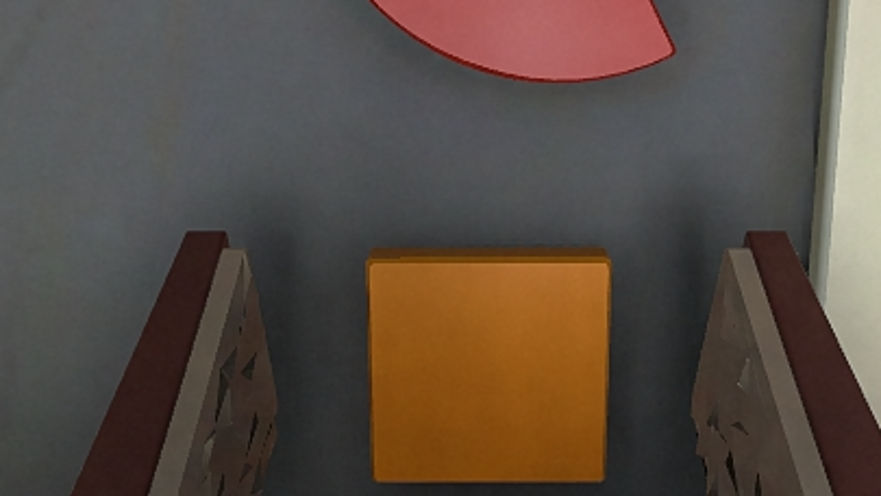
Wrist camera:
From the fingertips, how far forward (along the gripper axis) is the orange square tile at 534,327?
about 0.8cm

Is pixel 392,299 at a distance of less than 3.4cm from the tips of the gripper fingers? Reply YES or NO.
YES

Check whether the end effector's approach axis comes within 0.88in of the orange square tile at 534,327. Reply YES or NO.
YES

